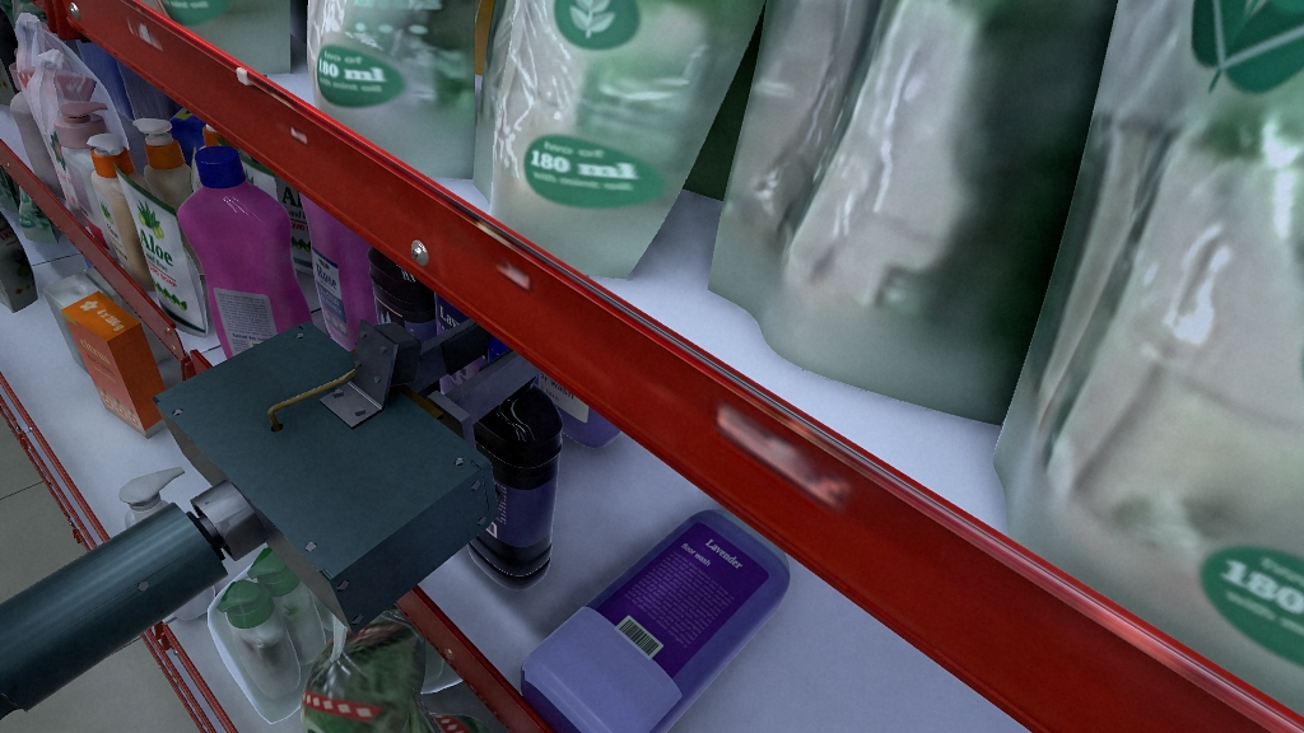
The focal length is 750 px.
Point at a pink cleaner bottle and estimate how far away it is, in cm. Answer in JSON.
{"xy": [212, 222], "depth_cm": 57.2}
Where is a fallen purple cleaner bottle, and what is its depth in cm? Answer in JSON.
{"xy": [684, 593], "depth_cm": 49.9}
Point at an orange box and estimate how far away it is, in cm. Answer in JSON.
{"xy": [120, 339], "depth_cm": 95.3}
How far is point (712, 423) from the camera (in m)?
0.227
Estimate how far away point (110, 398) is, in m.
1.044
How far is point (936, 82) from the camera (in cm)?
19.4
